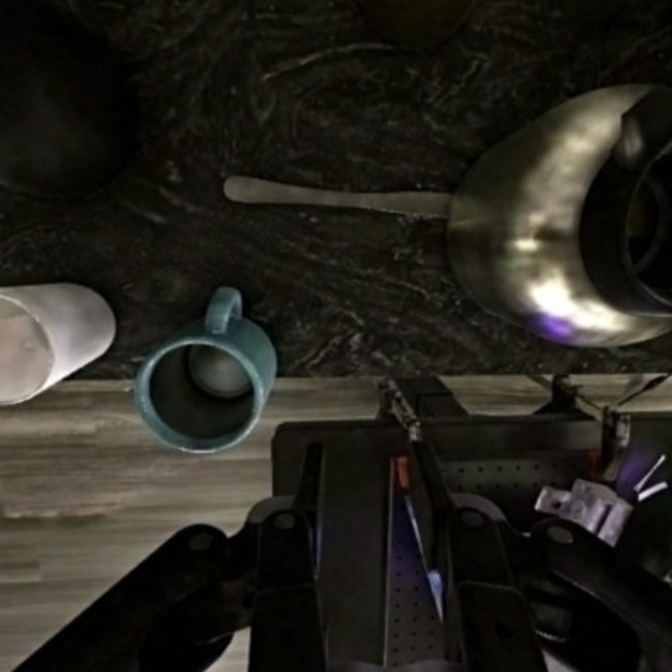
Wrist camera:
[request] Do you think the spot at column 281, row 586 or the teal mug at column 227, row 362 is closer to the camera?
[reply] the spot at column 281, row 586
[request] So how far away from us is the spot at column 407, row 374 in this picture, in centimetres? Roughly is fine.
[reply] 34cm
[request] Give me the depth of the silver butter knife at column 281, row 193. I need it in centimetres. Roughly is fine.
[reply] 30cm
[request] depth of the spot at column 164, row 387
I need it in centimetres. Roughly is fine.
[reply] 28cm
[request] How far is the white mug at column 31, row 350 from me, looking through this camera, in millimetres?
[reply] 299mm
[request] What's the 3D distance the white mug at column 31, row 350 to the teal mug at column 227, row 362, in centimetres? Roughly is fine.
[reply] 15cm
